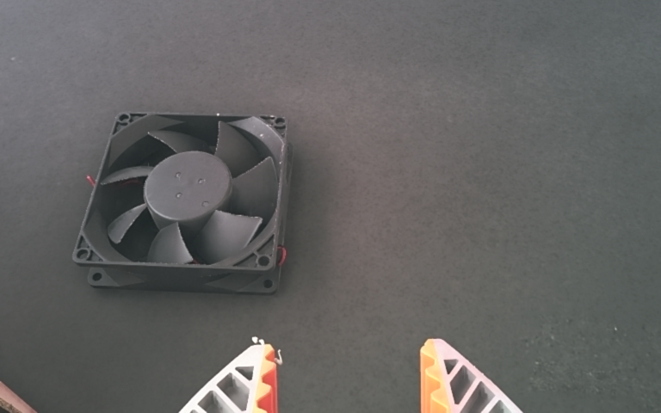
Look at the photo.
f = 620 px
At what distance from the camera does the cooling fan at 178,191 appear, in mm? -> That's 298 millimeters.
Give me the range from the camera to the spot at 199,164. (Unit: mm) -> The spot at 199,164 sits about 307 millimeters away.
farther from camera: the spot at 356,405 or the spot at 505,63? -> It's the spot at 505,63.
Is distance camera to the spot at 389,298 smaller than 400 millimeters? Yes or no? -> yes
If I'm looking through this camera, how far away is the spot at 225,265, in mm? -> The depth is 274 millimeters.
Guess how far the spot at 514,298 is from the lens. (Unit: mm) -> Maybe 289 millimeters.
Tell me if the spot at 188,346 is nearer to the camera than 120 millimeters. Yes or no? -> no
